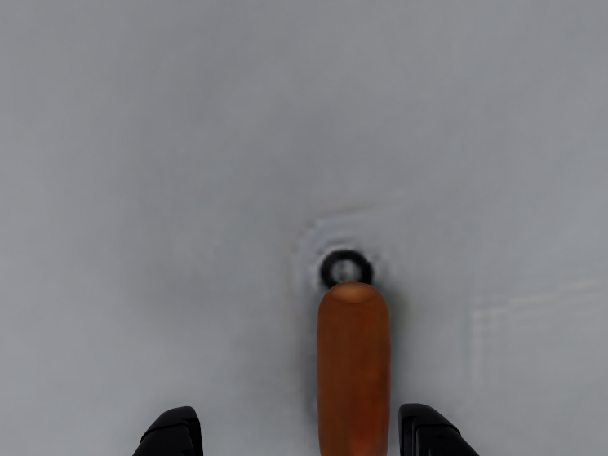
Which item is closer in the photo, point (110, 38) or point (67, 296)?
point (110, 38)

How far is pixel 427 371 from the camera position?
0.637 feet

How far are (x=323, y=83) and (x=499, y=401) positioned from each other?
0.263 ft

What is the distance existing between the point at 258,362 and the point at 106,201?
0.157 feet

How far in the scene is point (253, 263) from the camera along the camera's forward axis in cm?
18.7

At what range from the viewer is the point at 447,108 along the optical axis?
169 millimetres

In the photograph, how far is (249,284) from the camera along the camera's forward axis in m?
0.189

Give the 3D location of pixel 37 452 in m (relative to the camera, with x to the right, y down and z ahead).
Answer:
(-0.062, 0.052, 0.213)

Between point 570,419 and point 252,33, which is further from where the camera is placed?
point 570,419

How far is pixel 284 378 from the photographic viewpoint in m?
0.198

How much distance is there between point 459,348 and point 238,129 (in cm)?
6.6

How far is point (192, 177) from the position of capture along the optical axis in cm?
18.0

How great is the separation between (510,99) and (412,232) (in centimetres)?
3.3

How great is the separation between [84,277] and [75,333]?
14 mm

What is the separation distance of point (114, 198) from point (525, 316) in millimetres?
88

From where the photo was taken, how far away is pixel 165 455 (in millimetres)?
156

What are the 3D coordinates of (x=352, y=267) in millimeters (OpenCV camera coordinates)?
(10, 8, 185)

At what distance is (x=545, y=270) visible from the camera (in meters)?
0.181

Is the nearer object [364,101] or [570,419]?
[364,101]

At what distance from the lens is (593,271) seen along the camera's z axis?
18.1cm

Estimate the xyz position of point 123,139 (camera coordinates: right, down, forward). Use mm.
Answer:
(-35, -17, 178)
